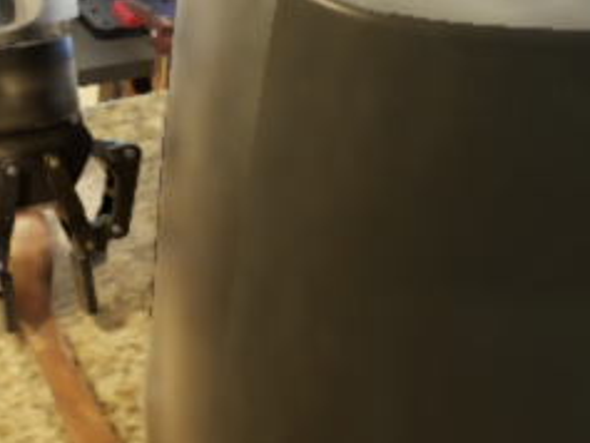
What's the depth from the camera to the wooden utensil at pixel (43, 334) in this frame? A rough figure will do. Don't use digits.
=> Eighty-five centimetres
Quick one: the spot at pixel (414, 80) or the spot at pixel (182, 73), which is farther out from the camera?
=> The spot at pixel (182, 73)
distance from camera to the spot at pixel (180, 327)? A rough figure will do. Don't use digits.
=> Sixty-seven centimetres
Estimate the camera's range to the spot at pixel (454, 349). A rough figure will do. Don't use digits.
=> Fifty-eight centimetres
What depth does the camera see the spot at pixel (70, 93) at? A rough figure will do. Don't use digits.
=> Eighty-one centimetres
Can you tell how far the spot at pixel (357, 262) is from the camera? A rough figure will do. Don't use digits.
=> Fifty-five centimetres
